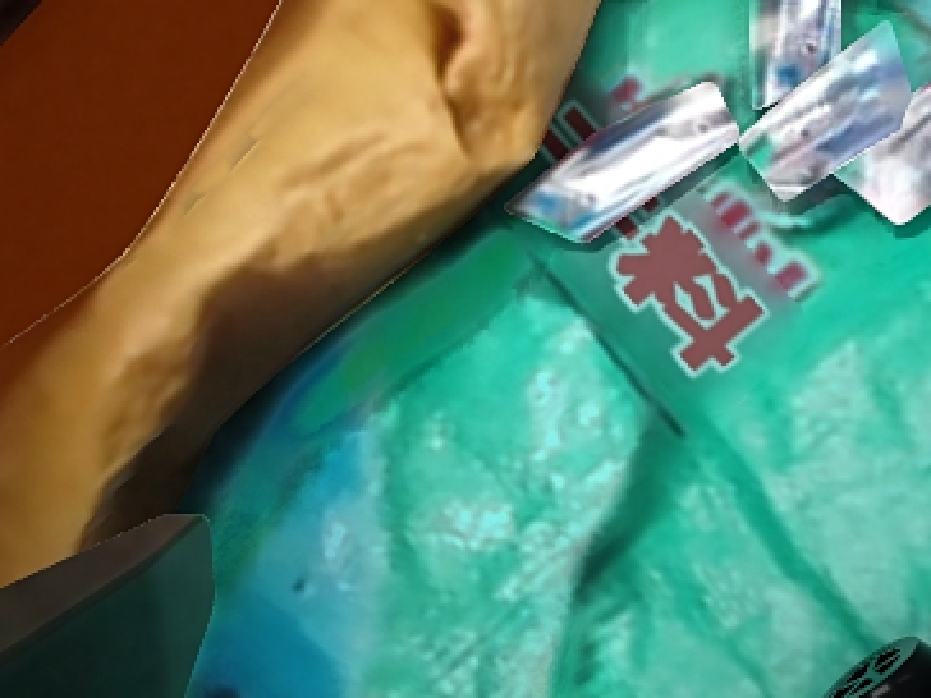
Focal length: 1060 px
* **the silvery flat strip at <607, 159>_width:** 2.2cm.
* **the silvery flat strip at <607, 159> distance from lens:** 26.3cm.
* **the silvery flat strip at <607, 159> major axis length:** 5.6cm.
